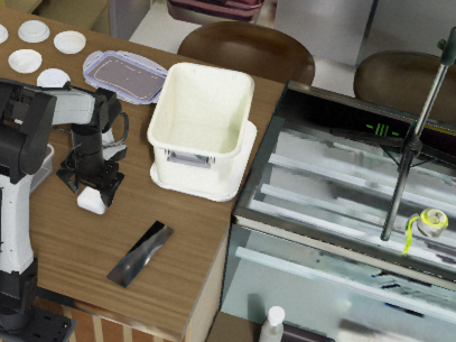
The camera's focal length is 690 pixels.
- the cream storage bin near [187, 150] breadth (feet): 0.7
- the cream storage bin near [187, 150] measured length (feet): 1.0
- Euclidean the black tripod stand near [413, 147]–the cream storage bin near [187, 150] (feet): 1.6
